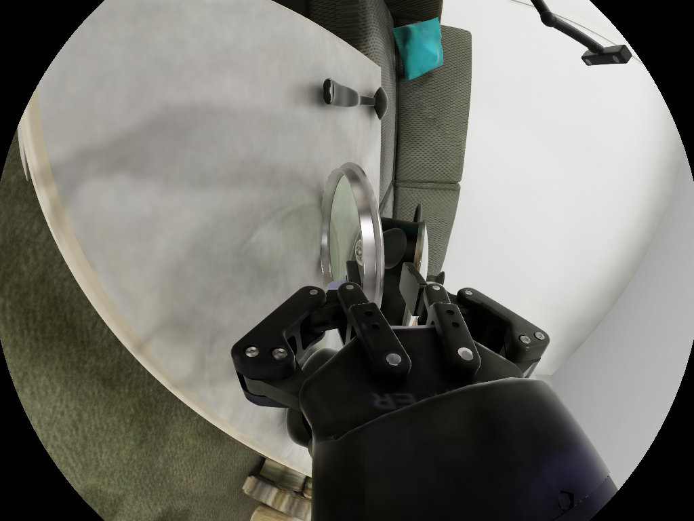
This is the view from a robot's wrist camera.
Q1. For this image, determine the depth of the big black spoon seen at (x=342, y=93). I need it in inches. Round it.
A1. 8 inches.

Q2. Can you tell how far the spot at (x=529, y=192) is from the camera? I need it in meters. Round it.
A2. 1.15 meters from the camera.

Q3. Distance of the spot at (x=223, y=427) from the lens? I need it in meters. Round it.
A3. 0.14 meters from the camera.

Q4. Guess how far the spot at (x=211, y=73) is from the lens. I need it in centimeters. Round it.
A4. Estimated at 8 centimeters.

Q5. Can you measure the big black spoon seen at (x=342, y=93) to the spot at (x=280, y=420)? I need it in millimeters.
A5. About 361 millimeters, straight-line.

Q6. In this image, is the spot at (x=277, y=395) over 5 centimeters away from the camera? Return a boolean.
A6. True

